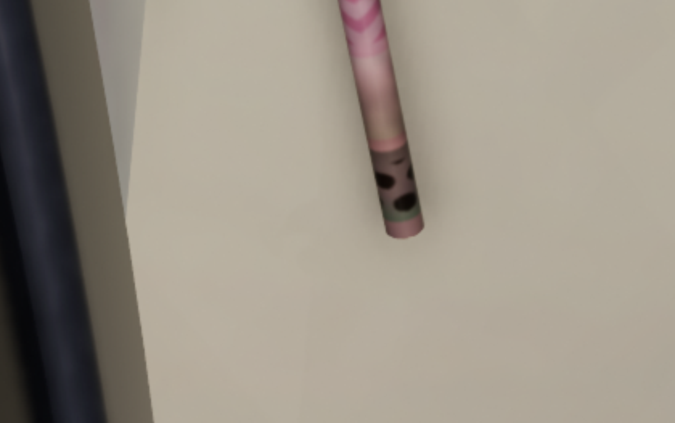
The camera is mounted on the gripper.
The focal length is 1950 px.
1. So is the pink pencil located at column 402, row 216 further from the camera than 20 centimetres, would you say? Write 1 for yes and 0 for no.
1
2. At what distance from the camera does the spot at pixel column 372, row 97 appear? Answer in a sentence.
I'd say 36.7 centimetres.
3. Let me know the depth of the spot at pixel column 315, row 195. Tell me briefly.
Somewhere near 38.8 centimetres.
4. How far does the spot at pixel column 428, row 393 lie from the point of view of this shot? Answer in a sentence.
I'd say 41.4 centimetres.
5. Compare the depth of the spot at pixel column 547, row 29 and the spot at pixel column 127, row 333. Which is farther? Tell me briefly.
the spot at pixel column 547, row 29
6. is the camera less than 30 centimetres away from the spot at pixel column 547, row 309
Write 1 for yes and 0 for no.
0
